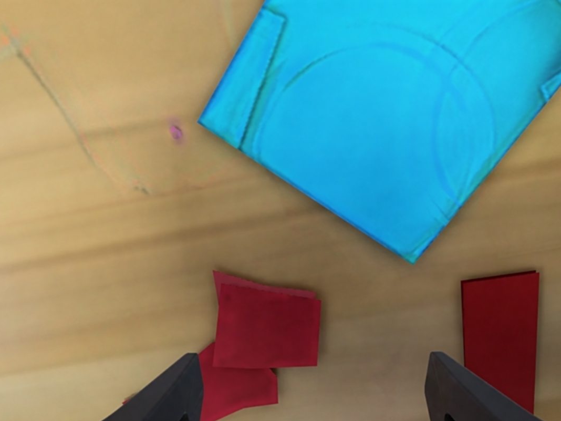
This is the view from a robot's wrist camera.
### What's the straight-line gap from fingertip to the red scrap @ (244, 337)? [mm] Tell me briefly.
It measures 60 mm.

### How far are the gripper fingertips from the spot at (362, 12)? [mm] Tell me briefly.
Around 107 mm to the spot at (362, 12).

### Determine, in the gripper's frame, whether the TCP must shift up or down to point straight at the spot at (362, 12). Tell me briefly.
You'd move up.

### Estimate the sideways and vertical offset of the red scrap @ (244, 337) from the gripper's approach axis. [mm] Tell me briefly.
The gripper should go 25 mm left and 29 mm down.

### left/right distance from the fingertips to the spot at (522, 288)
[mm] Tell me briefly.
For the spot at (522, 288): 80 mm right.

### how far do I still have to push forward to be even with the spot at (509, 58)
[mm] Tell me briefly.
About 63 mm.

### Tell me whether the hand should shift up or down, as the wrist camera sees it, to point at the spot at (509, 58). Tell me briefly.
Move up in the image.

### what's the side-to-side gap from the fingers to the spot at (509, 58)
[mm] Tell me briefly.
Maybe 60 mm right.

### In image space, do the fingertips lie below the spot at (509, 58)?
Yes.

